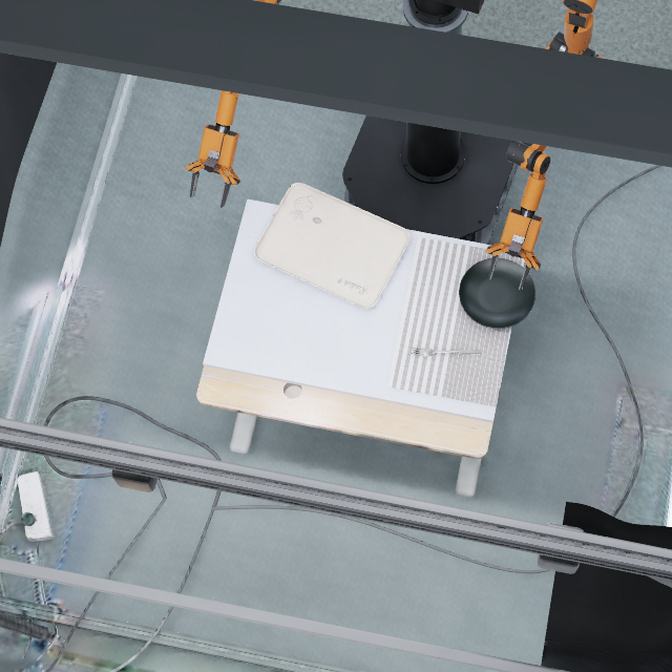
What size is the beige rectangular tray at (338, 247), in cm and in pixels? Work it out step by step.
Actual span ≈ 37.4 cm
Edges: (272, 217), (392, 272)
Span in the image = sqrt((392 - 272)^2 + (272 - 217)^2) = 132 px
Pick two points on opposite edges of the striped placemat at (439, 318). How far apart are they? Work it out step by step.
Actual span ≈ 29.5 cm
Edges: (402, 311), (509, 331)
Span in the image = sqrt((509 - 402)^2 + (331 - 311)^2) = 109 px
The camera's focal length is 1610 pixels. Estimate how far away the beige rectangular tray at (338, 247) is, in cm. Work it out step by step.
Depth = focal length * actual span / span in the image = 1610 * 37.4 / 132 = 456.2 cm
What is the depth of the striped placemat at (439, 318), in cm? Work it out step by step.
Depth = focal length * actual span / span in the image = 1610 * 29.5 / 109 = 435.7 cm
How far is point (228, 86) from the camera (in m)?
2.114
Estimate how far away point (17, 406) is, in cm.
493.5
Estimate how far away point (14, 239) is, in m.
5.133
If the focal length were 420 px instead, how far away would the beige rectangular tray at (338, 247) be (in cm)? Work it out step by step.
Depth = focal length * actual span / span in the image = 420 * 37.4 / 132 = 119.0 cm
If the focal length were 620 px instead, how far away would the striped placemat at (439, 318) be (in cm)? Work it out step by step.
Depth = focal length * actual span / span in the image = 620 * 29.5 / 109 = 167.8 cm
